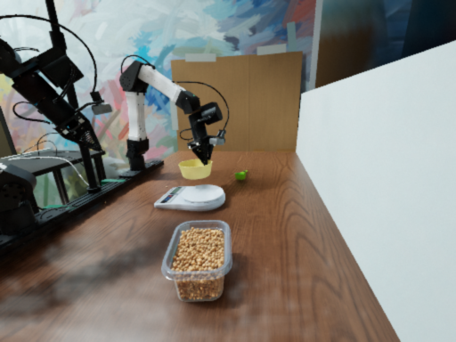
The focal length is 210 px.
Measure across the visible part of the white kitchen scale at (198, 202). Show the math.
Real span ≈ 22.3 cm
Opposite edges: (160, 197), (225, 197)
Span in pixels = 225 - 160 = 65 px
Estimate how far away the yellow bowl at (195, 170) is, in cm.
72.1
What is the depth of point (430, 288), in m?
0.240
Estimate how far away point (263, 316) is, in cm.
32.4
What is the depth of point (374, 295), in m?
0.354
